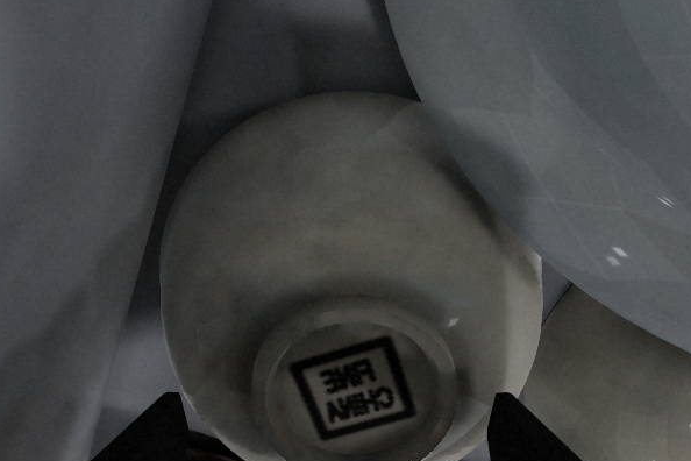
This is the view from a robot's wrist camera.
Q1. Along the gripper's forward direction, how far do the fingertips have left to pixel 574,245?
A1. 1.1 centimetres

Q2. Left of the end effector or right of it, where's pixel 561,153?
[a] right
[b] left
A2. a

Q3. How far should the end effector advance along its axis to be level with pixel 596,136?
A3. 1.4 centimetres

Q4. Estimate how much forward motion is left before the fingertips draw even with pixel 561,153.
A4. 1.7 centimetres

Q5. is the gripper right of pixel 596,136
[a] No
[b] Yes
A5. a

